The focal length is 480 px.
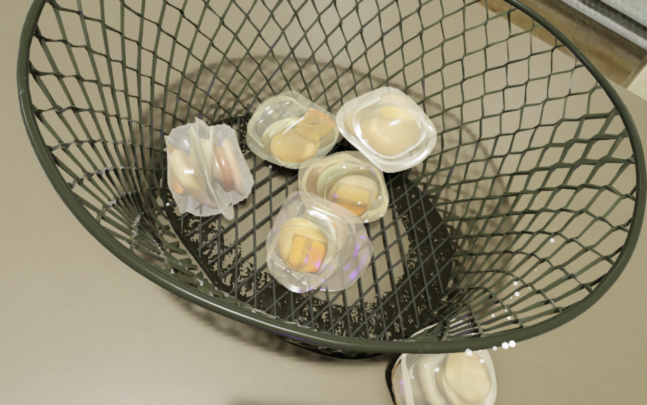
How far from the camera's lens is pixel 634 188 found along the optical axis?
0.159 m

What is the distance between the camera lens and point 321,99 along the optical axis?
0.294m

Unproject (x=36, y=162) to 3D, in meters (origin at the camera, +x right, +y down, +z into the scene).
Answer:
(-0.137, -0.019, 0.230)

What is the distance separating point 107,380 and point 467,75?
285 millimetres

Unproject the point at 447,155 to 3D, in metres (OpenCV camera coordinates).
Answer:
(0.075, -0.028, 0.294)

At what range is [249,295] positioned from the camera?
0.727 ft

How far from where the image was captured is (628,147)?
33.9cm

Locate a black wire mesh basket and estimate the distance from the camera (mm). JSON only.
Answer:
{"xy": [242, 314], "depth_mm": 110}

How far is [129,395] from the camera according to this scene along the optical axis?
190 millimetres

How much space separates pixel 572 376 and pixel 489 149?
0.138 metres

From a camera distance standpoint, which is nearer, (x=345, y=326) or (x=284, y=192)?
(x=345, y=326)

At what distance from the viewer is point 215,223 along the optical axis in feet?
0.773

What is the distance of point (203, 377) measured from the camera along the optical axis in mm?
200

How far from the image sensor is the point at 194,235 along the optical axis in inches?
9.06

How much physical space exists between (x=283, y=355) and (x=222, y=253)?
0.054m

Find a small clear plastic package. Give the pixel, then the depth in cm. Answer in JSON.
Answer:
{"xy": [299, 254], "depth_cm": 20.5}

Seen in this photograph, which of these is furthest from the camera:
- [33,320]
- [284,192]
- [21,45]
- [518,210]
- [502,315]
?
[518,210]

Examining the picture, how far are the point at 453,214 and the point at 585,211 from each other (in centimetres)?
10.3

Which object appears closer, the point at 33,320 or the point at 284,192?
the point at 33,320
